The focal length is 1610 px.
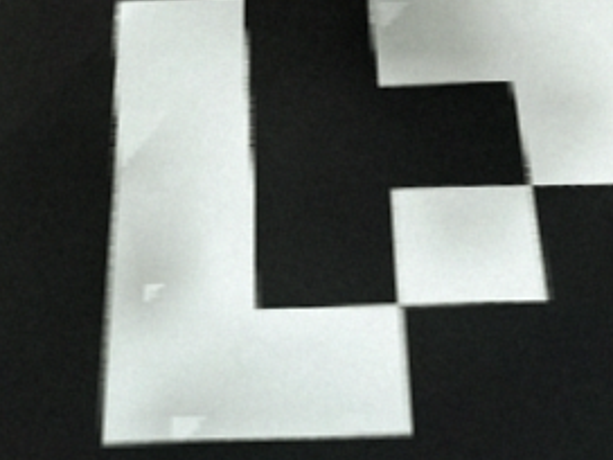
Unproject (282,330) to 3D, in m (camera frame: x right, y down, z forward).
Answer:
(-0.001, 0.006, 0.088)

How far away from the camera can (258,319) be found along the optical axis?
8.9cm

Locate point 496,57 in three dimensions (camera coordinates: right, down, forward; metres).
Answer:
(0.012, -0.011, 0.100)

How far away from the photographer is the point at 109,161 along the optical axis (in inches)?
3.77

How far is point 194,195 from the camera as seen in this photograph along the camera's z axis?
0.309ft

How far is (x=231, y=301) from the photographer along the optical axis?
0.294ft

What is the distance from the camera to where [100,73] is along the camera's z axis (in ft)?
0.328

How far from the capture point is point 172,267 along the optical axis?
9.1 centimetres

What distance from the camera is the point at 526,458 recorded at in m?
0.084

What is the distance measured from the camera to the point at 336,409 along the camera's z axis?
86 mm

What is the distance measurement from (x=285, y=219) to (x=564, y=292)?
0.65 inches

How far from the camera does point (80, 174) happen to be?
9.5cm

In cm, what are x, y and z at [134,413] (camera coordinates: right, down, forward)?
(-0.9, 1.0, 8.5)

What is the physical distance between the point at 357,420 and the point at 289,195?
0.015 metres
